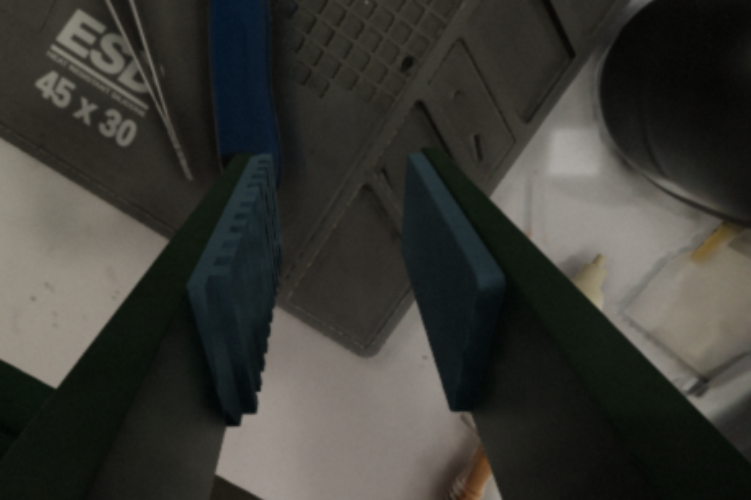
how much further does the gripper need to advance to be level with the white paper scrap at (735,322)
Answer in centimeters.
About 4.4 cm.
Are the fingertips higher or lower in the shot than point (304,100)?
In the shot, the fingertips appear lower than point (304,100).
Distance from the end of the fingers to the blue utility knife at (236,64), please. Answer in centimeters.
I'd put it at 8.3 cm.
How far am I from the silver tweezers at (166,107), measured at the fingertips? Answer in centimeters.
Something like 9.7 cm.
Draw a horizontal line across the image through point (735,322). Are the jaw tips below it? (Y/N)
N.
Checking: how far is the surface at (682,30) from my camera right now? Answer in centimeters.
Estimated at 13.0 cm.
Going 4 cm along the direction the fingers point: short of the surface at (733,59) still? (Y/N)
Y
